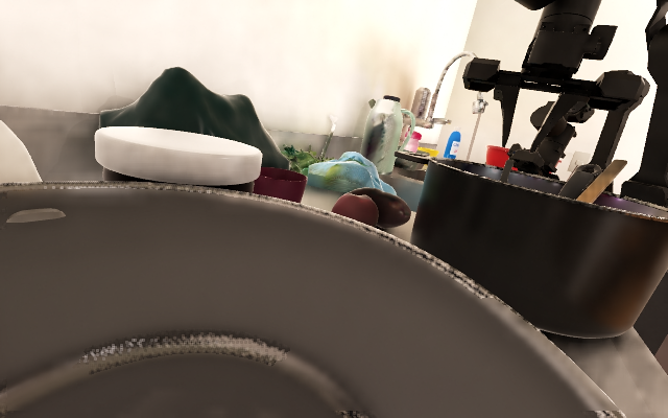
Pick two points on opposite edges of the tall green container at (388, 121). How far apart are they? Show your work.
Real span ≈ 21.5 cm
Opposite edges: (381, 174), (394, 101)
Apparent span = √((394 − 381)² + (174 − 101)²) = 74 px
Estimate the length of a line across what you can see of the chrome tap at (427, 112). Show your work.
Real span ≈ 17.7 cm
Opposite edges: (418, 87), (433, 127)
Apparent span = √((433 − 418)² + (127 − 87)²) = 43 px
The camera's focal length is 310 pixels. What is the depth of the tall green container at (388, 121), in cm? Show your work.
Distance = focal length × real span ÷ apparent span = 310 × 21.5 ÷ 74 = 90.1 cm
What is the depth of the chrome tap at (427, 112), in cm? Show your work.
Distance = focal length × real span ÷ apparent span = 310 × 17.7 ÷ 43 = 127.6 cm
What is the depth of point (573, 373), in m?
0.074
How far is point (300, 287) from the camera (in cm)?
17.0
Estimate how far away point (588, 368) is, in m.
0.230
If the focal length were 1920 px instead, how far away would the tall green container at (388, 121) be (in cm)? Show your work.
Distance = focal length × real span ÷ apparent span = 1920 × 21.5 ÷ 74 = 557.8 cm
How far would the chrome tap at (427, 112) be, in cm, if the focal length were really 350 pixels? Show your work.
Distance = focal length × real span ÷ apparent span = 350 × 17.7 ÷ 43 = 144.1 cm
